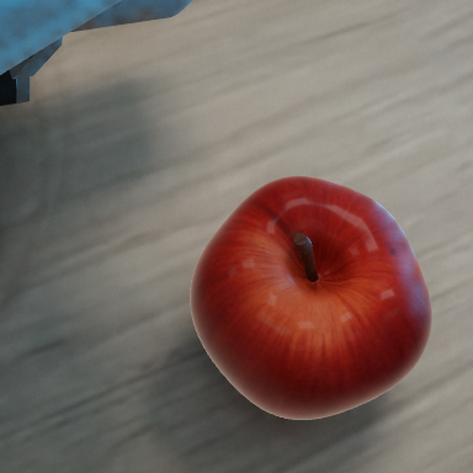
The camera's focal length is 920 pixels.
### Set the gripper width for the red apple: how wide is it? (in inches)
around 2.8 inches

